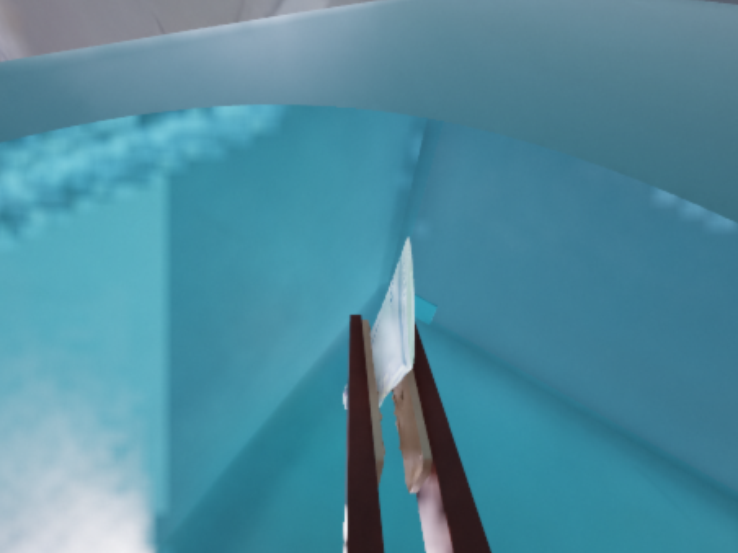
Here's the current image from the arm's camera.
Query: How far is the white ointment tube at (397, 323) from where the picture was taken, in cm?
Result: 7.4 centimeters or so.
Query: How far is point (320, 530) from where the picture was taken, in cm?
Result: 15.9 centimeters or so.
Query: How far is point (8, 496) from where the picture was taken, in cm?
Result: 5.7 centimeters or so.
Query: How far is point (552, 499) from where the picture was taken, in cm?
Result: 17.5 centimeters or so.
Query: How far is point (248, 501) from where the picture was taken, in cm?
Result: 15.8 centimeters or so.
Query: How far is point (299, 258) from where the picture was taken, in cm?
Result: 10.1 centimeters or so.
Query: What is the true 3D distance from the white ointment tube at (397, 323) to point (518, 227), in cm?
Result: About 8.5 centimeters, straight-line.
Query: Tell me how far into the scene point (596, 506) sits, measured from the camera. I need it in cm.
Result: 17.6 centimeters or so.
